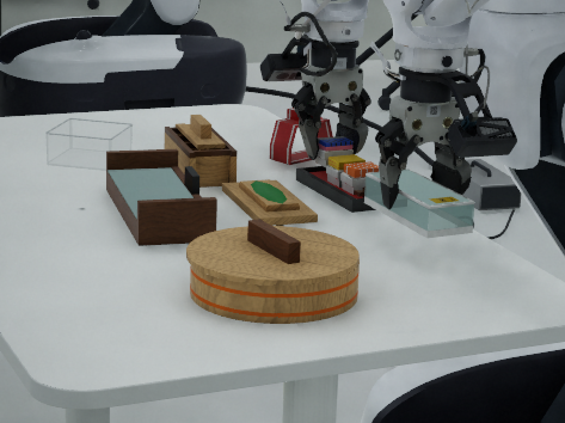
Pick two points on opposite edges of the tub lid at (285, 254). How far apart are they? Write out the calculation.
Actual span ≈ 17.7 cm
Edge pixels: (188, 244), (359, 262)
Span in pixels = √((359 - 188)² + (262 - 244)²) = 172 px
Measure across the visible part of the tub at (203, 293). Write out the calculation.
Actual span ≈ 16.9 cm
Edge pixels: (190, 294), (358, 293)
Span in pixels = √((358 - 190)² + (294 - 293)²) = 168 px
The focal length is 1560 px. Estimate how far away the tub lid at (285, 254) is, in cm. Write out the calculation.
Depth = focal length · actual span / span in pixels = 1560 · 17.7 / 172 = 160.5 cm
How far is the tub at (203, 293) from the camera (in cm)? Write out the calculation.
Depth = focal length · actual span / span in pixels = 1560 · 16.9 / 168 = 156.9 cm
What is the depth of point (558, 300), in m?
1.64
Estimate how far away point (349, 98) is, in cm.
198.6
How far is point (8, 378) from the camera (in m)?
3.05
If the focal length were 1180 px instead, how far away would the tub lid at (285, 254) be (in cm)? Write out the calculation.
Depth = focal length · actual span / span in pixels = 1180 · 17.7 / 172 = 121.4 cm
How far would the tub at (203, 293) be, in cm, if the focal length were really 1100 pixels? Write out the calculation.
Depth = focal length · actual span / span in pixels = 1100 · 16.9 / 168 = 110.7 cm
